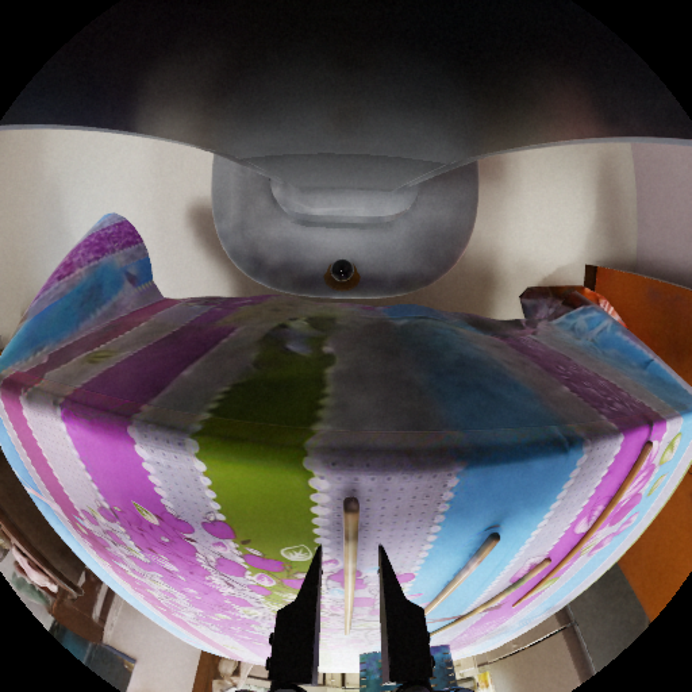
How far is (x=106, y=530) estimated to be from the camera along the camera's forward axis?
0.130 m

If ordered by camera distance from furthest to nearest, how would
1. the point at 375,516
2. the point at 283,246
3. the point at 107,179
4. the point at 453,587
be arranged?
the point at 107,179 → the point at 283,246 → the point at 453,587 → the point at 375,516

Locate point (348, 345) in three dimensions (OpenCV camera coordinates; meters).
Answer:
(0.001, -0.001, 0.208)

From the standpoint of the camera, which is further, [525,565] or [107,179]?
[107,179]

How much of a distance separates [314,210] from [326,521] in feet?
1.331

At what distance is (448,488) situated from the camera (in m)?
0.102

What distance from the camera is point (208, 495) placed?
104mm

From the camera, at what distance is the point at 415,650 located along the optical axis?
0.152 ft

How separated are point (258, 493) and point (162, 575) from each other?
0.602ft

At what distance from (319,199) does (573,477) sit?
0.438 metres

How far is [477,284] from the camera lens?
0.764 metres

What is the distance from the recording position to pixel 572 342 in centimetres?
27.0

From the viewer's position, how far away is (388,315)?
313 mm

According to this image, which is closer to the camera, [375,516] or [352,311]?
[375,516]

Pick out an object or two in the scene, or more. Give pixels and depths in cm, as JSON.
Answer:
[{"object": "tan wooden chopstick", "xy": [353, 506], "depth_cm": 9.5}, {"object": "brown wooden chopstick", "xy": [550, 575], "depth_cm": 14.8}]

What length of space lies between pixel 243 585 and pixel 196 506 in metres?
0.096

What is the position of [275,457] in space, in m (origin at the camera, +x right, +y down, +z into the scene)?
(-0.026, 0.041, 0.096)

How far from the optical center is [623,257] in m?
0.706
